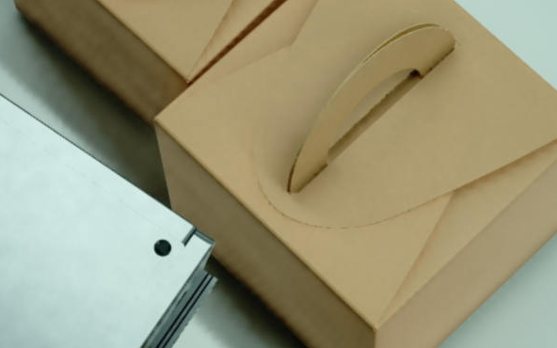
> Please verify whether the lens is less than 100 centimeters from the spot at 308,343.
Yes
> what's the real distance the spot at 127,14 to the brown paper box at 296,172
In the real scene, the spot at 127,14 and the brown paper box at 296,172 are separated by 8.0 centimeters, point to point.
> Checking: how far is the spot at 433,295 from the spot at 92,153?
A string stretched from the spot at 433,295 to the spot at 92,153 would measure 15.0 centimeters.
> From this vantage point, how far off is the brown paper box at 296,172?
The z-distance from the camera to the brown paper box at 296,172 is 63.3 centimeters.
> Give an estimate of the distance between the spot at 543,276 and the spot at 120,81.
Between the spot at 543,276 and the spot at 120,81, the distance is 15.6 centimeters.
